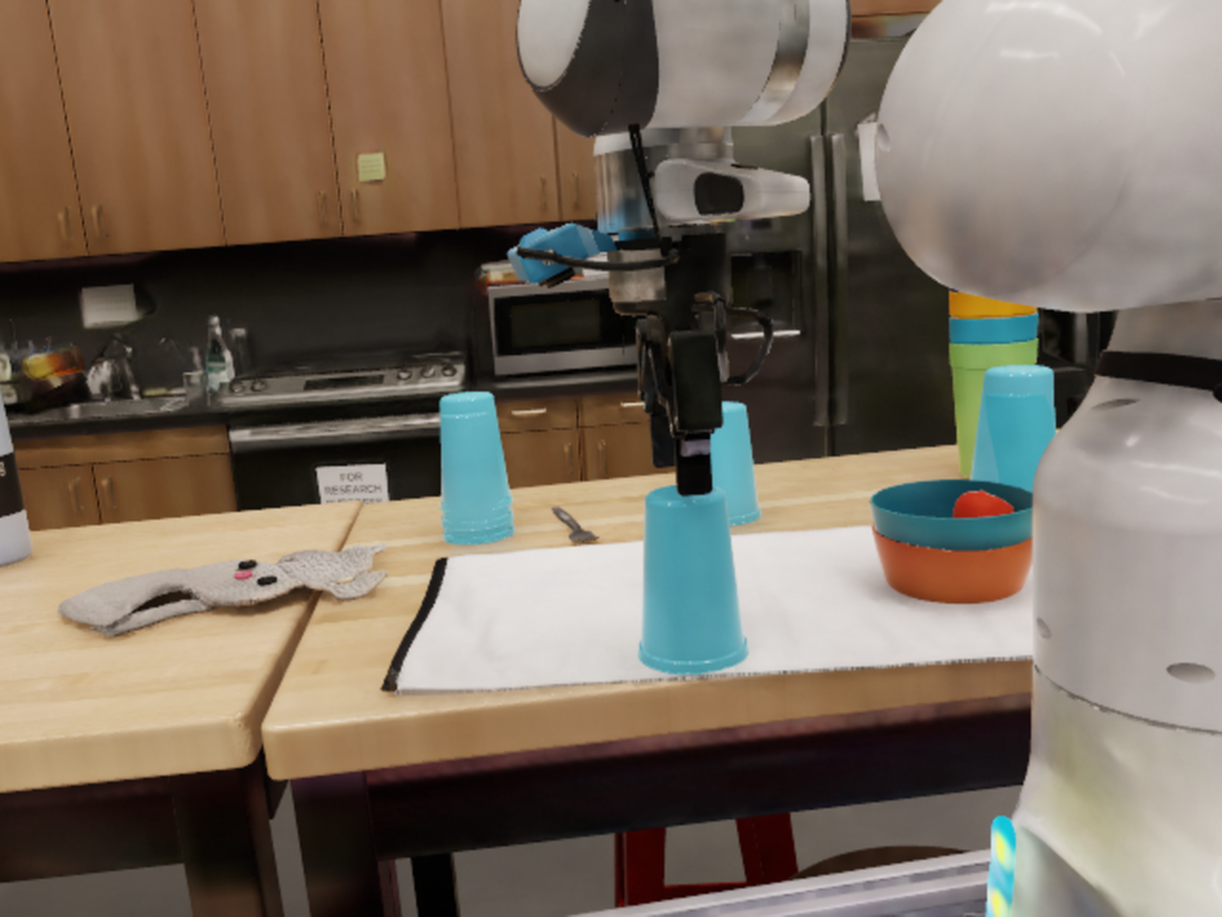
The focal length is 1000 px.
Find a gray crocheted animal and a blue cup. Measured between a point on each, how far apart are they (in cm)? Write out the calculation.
Gray crocheted animal: at (300, 570), depth ~ 95.1 cm
Blue cup: at (703, 637), depth ~ 65.3 cm
Offset across the image ~ 33.8 cm
Depth offset = 95.1 - 65.3 = 29.8 cm
Distance = sqrt(offset across the image**2 + depth offset**2) = sqrt(33.8**2 + 29.8**2) = 45.1 cm
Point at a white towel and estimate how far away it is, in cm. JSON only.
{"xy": [461, 625], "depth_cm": 77.3}
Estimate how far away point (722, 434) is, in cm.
98.2
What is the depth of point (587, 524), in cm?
104.4
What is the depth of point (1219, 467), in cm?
32.2
